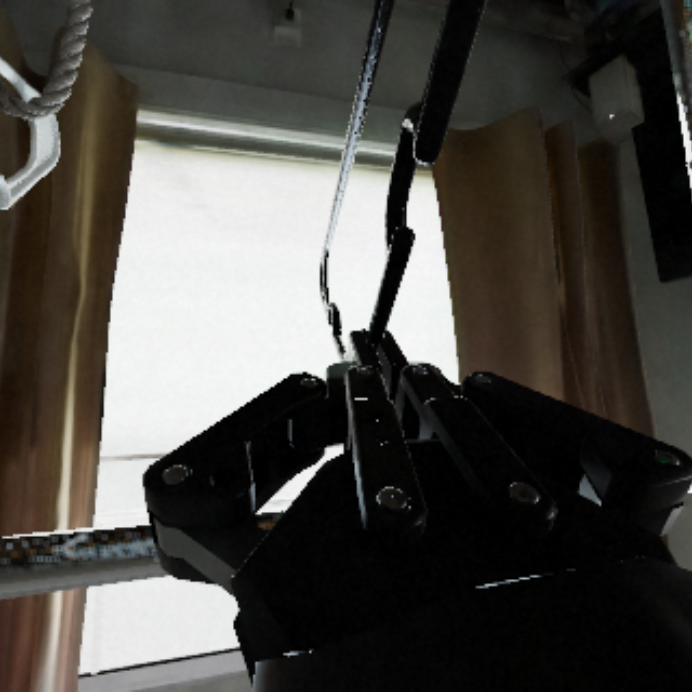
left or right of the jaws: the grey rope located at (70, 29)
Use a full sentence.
For alignment with the grey rope located at (70, 29), the direction of travel is left.
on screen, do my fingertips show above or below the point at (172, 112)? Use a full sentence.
In the photo, the fingertips are below the point at (172, 112).
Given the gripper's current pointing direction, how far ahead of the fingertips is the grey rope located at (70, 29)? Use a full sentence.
In the gripper's forward direction, the gap from the tips to the grey rope located at (70, 29) measures 0.163 meters.
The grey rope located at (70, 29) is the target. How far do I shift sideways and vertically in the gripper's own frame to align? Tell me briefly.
Shift 0.164 meters to the left and 0.146 meters up.
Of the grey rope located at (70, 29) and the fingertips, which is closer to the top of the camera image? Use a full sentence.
The grey rope located at (70, 29) is closer to the top edge than the fingertips.
